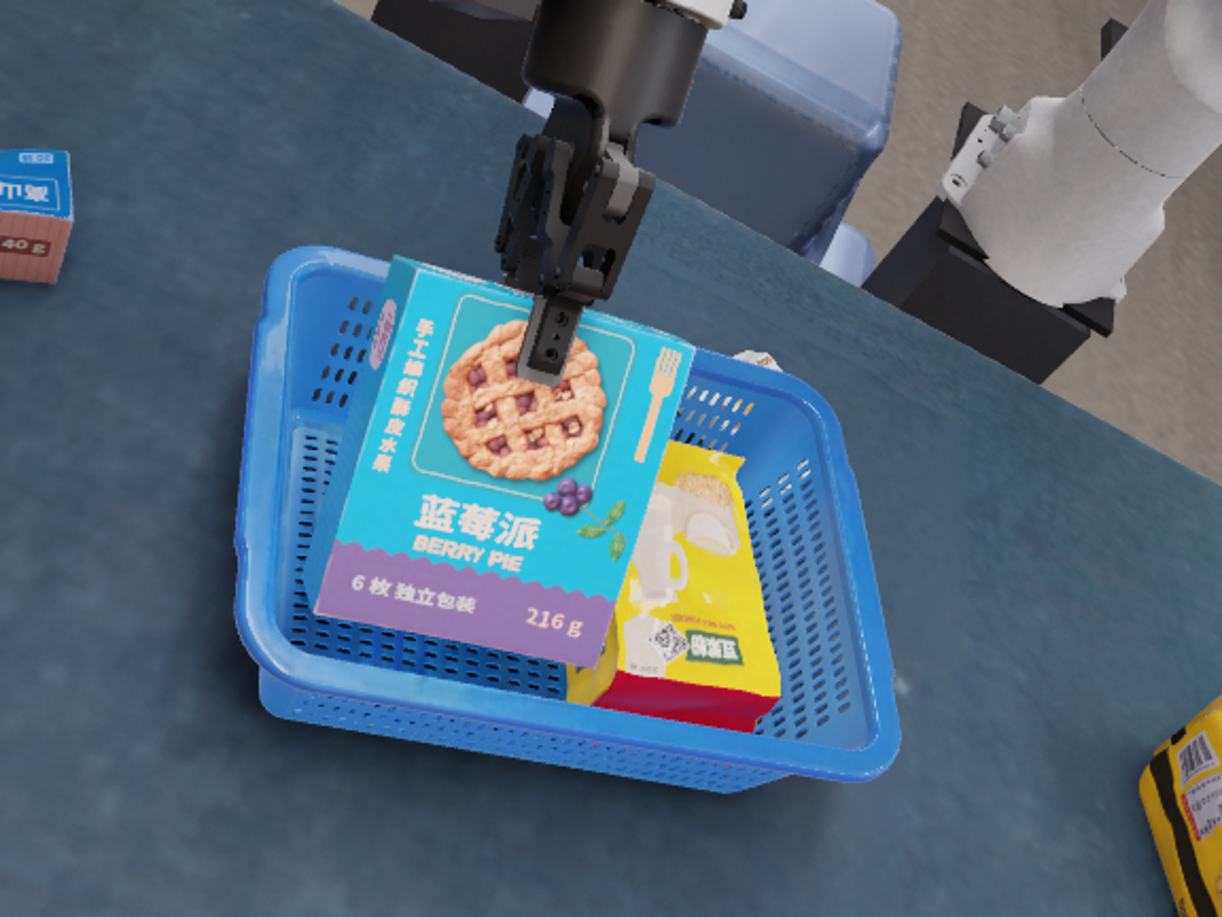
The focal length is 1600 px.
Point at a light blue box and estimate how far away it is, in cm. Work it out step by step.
Location: (435, 495)
Edges: (343, 431), (644, 517)
Span in pixels = √((644 − 343)² + (517 − 431)²) = 313 px
True span ≈ 14.5 cm
Distance = focal length × true span / span in pixels = 1600 × 14.5 / 313 = 74.1 cm
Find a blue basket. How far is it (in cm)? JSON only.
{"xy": [298, 283], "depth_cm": 83.0}
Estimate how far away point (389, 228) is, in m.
1.035
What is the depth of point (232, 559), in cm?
83.9
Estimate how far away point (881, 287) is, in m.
1.445
